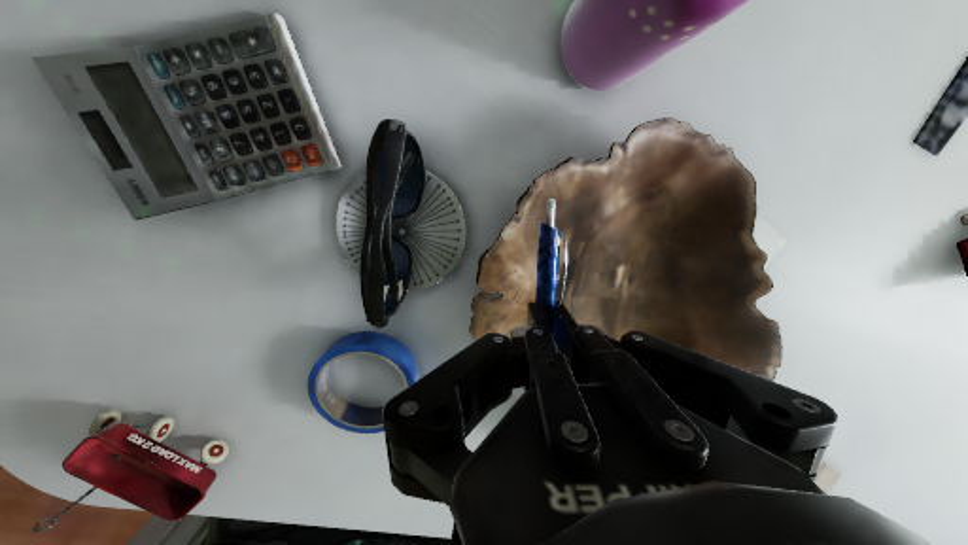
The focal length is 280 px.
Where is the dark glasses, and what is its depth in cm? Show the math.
Pixel: (405, 180)
Edge pixels: (386, 325), (399, 121)
Span in the image = √((399 − 386)² + (325 − 121)²) = 204 px
True span ≈ 14.0 cm
Distance from the camera = focal length × true span ÷ span in the image = 280 × 14.0 ÷ 204 = 19.2 cm
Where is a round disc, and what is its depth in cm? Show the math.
Pixel: (439, 250)
Edge pixels: (399, 237), (464, 218)
Span in the image = √((464 − 399)² + (237 − 218)²) = 68 px
True span ≈ 5.6 cm
Distance from the camera = focal length × true span ÷ span in the image = 280 × 5.6 ÷ 68 = 23.1 cm
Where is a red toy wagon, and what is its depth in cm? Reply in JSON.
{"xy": [112, 460], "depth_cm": 24.7}
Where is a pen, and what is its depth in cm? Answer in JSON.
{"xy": [549, 294], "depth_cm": 15.3}
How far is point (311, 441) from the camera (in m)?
0.290
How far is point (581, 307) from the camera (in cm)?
25.7
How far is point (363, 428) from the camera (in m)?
0.261
